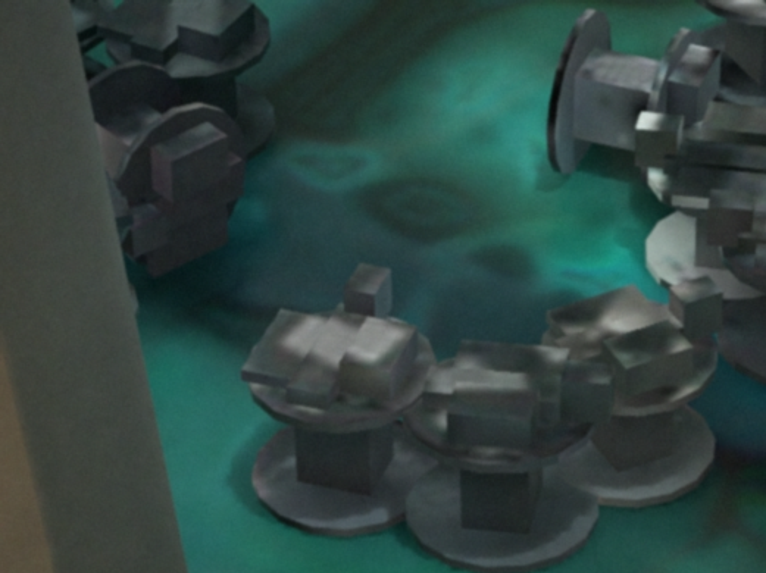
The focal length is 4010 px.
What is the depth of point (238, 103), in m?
0.719
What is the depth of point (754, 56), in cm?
72.3
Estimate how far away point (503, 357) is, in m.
0.623
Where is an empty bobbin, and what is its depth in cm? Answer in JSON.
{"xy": [365, 463], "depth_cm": 62.8}
